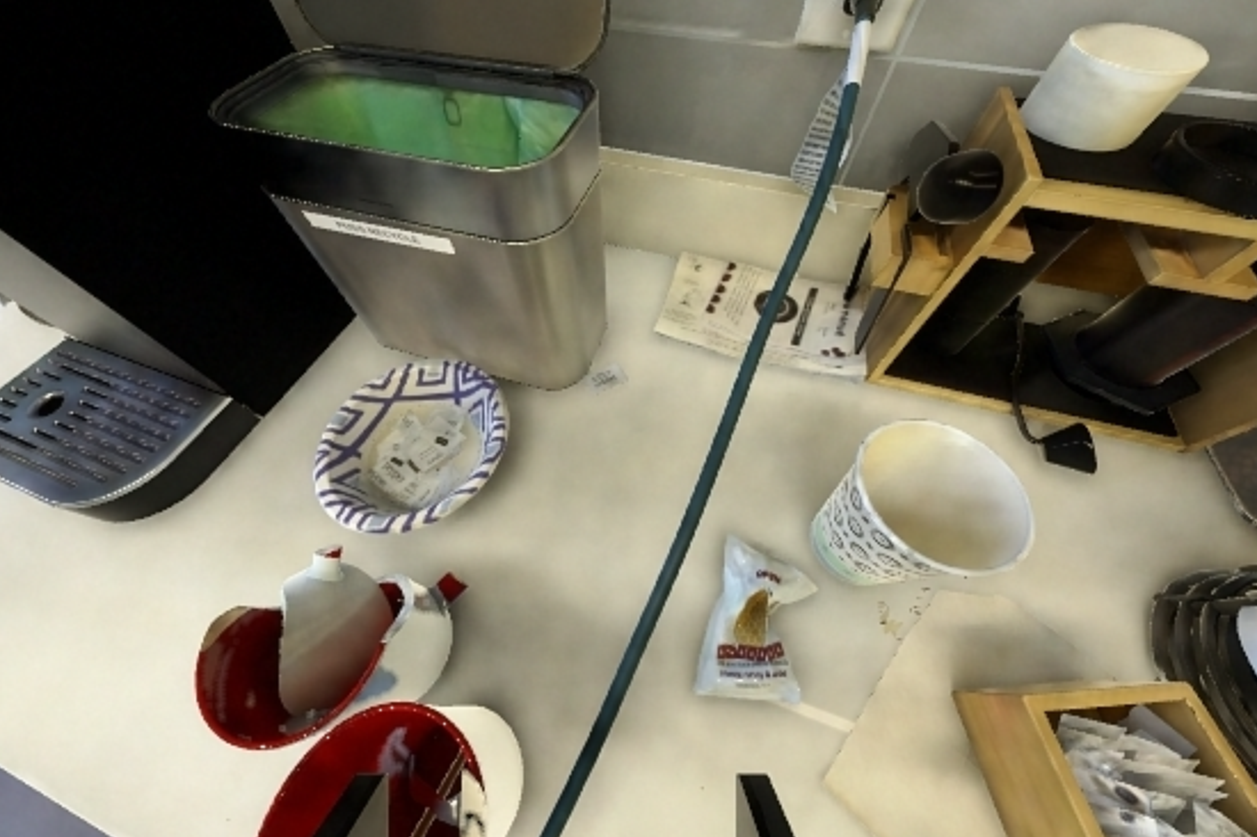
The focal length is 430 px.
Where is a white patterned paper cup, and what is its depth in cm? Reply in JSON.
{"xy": [899, 490], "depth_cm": 30.6}
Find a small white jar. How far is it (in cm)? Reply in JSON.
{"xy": [1114, 108], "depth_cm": 24.2}
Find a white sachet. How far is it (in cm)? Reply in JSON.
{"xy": [730, 666], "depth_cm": 27.5}
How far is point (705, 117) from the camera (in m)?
0.403
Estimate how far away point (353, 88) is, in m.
0.344
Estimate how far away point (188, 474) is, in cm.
35.4
